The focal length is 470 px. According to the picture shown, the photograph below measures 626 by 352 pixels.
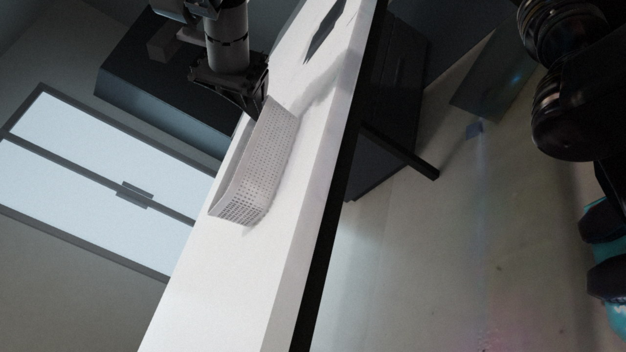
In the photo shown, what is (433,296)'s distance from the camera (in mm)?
1472

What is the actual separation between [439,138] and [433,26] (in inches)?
37.30

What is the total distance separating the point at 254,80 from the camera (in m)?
0.652

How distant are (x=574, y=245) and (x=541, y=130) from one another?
0.659 meters

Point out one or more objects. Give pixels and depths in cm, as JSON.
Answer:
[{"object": "small gray container", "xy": [257, 161], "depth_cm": 62.0}]

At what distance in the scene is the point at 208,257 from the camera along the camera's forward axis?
834 millimetres

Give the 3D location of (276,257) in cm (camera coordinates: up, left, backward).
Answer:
(-8.4, 3.8, -48.3)

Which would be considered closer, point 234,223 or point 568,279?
point 234,223

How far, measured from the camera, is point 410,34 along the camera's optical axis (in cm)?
238.4

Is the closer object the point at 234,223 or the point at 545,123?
the point at 545,123

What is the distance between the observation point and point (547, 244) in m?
1.171

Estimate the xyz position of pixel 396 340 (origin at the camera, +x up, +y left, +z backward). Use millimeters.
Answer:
(-536, -272, -1528)

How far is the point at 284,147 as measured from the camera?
0.653m

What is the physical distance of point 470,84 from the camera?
1904mm

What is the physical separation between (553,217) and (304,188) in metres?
0.929

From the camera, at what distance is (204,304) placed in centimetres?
68.2

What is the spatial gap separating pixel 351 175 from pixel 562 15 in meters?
1.574

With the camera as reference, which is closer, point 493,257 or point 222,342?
point 222,342
